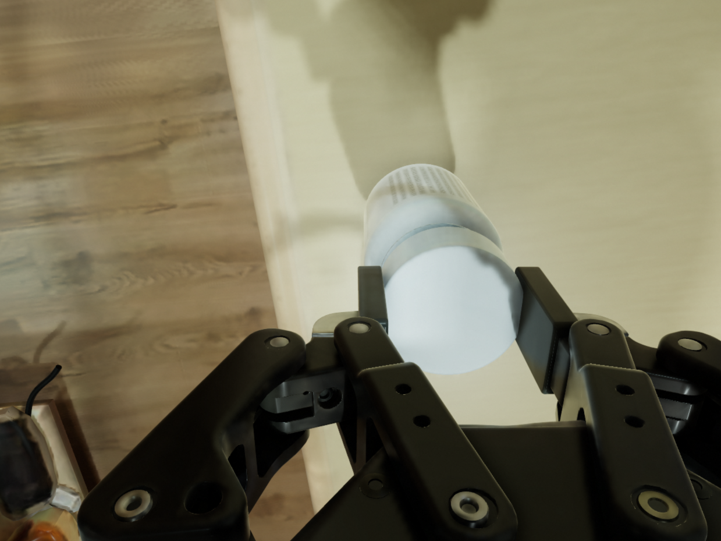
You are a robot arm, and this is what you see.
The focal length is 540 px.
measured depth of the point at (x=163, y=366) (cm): 123.3
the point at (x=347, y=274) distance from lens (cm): 29.2
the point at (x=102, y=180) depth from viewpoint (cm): 105.4
